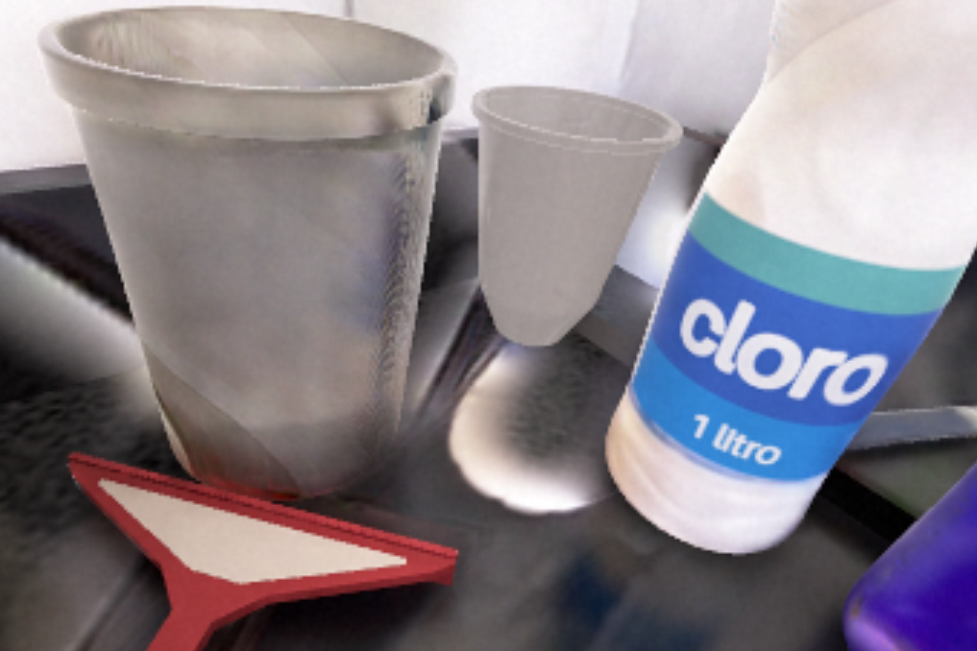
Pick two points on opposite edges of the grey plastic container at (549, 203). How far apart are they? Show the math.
True size: about 12.7 cm
Edges: (576, 89), (576, 324)
Apparent size = 324 - 89 = 235 px
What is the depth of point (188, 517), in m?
0.20
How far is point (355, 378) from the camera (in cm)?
20.2
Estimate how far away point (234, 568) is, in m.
0.19
